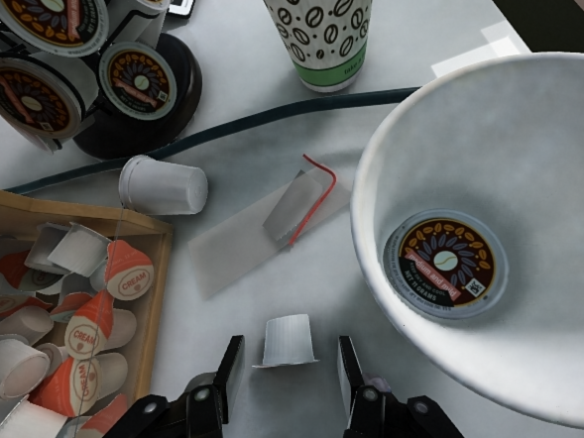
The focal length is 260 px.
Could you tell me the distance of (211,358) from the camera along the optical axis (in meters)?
0.185

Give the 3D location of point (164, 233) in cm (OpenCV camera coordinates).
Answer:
(-10.3, 1.2, 21.4)

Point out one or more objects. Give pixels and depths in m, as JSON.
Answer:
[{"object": "white capsule", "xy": [157, 192], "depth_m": 0.187}, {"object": "creamer cup", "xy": [293, 329], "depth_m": 0.151}, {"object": "dark cable", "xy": [249, 120], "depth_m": 0.190}, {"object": "coffee capsule", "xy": [457, 272], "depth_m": 0.114}]

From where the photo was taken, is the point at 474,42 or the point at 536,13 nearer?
the point at 474,42

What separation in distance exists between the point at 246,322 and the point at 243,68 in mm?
228

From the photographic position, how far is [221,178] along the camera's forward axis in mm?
225

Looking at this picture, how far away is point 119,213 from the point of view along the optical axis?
0.179m

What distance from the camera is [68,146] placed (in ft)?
0.941

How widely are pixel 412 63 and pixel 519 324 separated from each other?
199 mm

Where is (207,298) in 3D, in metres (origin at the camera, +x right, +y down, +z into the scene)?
(-0.063, 0.060, 0.198)

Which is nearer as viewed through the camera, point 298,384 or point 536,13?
point 298,384

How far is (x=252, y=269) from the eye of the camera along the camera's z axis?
19.5cm

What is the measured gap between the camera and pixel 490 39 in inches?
7.72

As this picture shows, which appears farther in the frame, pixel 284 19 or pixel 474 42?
pixel 474 42

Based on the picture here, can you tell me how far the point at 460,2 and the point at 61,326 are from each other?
1.370 ft

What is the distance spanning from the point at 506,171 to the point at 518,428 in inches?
5.32

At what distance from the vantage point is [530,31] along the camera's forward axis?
108.3cm

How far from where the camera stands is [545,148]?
0.292 feet
